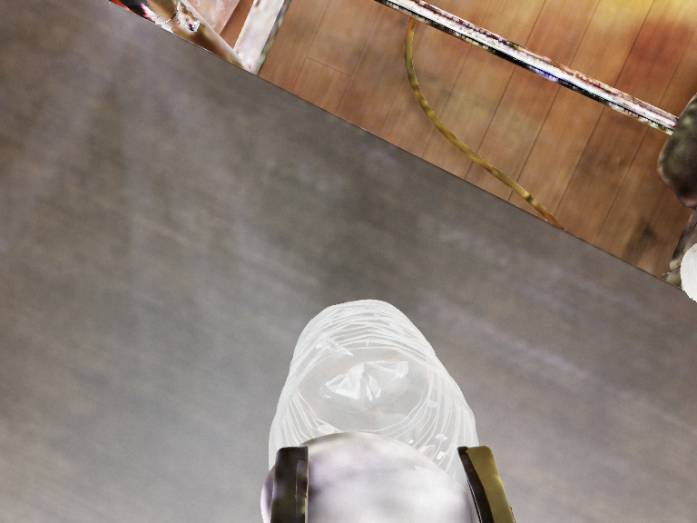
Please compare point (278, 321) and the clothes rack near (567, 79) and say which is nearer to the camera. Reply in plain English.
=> Looking at point (278, 321) and the clothes rack near (567, 79), what sits nearer the lens is point (278, 321).
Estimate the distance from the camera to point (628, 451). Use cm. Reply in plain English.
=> Along the camera's viewing axis, point (628, 451) is 39.5cm out.
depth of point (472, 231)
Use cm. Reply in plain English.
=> The distance from the camera to point (472, 231) is 38.6cm.
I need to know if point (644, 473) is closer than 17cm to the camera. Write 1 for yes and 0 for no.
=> 0
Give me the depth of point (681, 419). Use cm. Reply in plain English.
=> Point (681, 419) appears at a camera distance of 39.3cm.
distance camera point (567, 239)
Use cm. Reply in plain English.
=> The distance from the camera to point (567, 239) is 38.6cm.
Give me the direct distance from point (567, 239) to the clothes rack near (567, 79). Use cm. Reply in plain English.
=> Point (567, 239) and the clothes rack near (567, 79) are 37.0cm apart.
